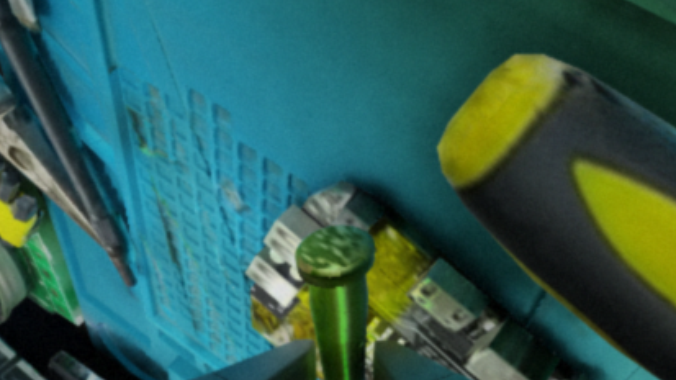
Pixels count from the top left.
nearer the camera? the needle nose pliers at x=5, y=135 or the green precision screwdriver at x=336, y=292
Return JSON. -> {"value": "green precision screwdriver"}
Need the farther of the spot at pixel x=594, y=122 and the spot at pixel x=143, y=179 from the camera. Return JSON. -> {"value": "spot at pixel x=143, y=179"}
Camera distance of the spot at pixel x=53, y=303 (m)? No need to be exact. Return JSON. -> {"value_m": 0.36}
